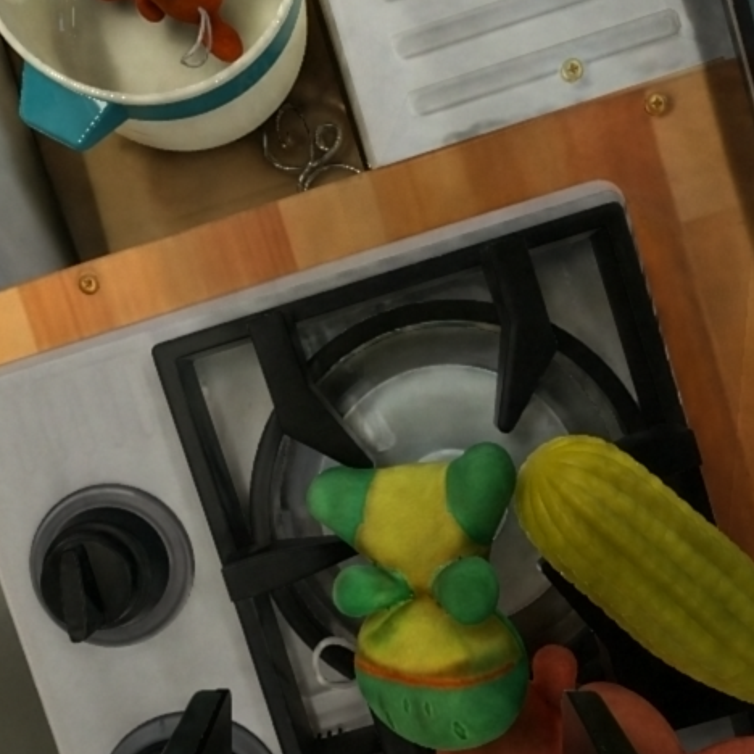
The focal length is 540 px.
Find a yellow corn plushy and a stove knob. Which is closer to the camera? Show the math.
Yellow corn plushy: pixel (604, 519), depth ≈ 11.0 cm
Stove knob: pixel (79, 566), depth ≈ 14.6 cm
Compare the depths: 11.0 < 14.6
Answer: yellow corn plushy
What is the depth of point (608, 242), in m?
0.149
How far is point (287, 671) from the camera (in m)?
0.162
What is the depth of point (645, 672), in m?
0.143
